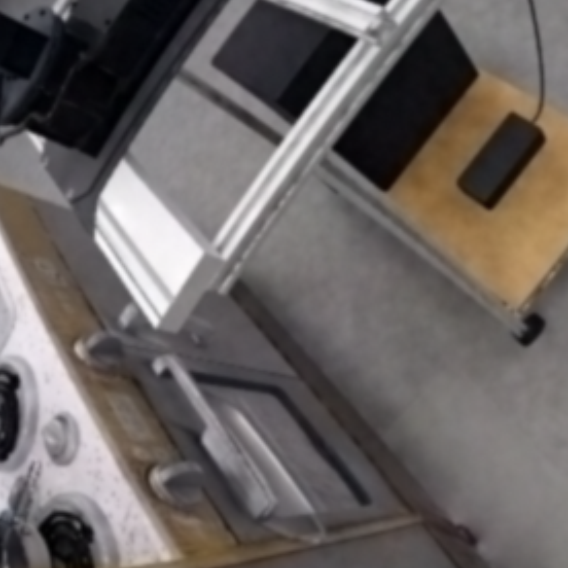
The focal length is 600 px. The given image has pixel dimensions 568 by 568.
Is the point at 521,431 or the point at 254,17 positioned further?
the point at 521,431

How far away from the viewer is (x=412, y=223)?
493 mm

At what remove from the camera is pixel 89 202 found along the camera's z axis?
0.462 meters

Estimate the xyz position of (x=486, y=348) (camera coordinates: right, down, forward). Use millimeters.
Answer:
(334, 100, 952)

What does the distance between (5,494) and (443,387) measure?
0.699 metres

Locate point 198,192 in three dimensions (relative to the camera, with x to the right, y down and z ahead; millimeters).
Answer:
(-203, -223, 1439)

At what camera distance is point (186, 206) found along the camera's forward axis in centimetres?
145.1

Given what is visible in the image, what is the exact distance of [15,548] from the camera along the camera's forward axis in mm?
498

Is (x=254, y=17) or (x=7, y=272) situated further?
(x=254, y=17)

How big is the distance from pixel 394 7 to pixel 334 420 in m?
0.710

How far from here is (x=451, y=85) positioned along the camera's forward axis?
863mm

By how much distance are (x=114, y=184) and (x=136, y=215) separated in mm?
46

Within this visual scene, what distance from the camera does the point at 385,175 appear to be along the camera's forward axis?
903 mm

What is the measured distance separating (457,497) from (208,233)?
802 mm

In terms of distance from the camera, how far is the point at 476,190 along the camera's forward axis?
2.654 ft

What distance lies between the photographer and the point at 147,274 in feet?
1.318
